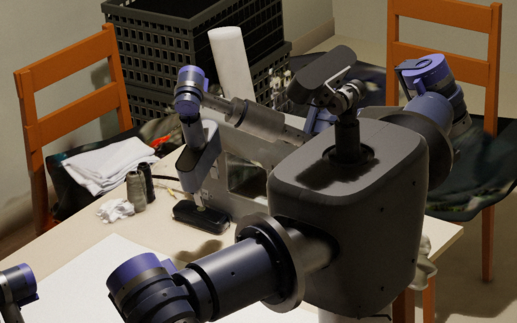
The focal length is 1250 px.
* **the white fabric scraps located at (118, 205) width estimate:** 0.08 m.
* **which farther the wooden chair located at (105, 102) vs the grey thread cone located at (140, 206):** The wooden chair.
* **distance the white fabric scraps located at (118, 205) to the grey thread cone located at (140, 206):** 0.06 m.
